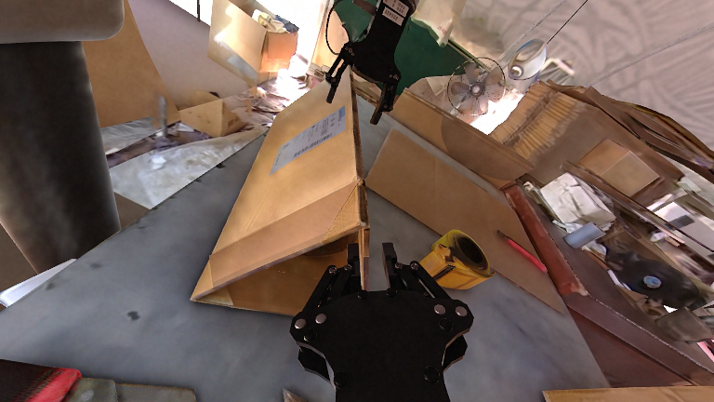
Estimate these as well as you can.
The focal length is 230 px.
Which object, the spot at <529, 260> or the small carton located at <607, 162>, has more distance to the camera?
=> small carton located at <607, 162>
Report the depth value at the spot at <225, 237>. Use centimeters.
=> 28.8
quick q: the spot at <272, 212> under 60 centimeters from the cam? Answer yes or no.
=> yes
Need the farther of the flat cardboard sheet located at <439, 191> and the cardboard sheets located at <456, 137> from the camera.
=> cardboard sheets
How distant is the cardboard sheets located at <456, 137> from the flat cardboard sheet located at <439, 191> (centimeters)?
=> 40.0
Work out how far the small carton located at <607, 162> is from the spot at <625, 175>. Use centimeters.
=> 8.4
Which is the far one, the spot at <625, 175> or the spot at <91, 399>?
=> spot at <625, 175>
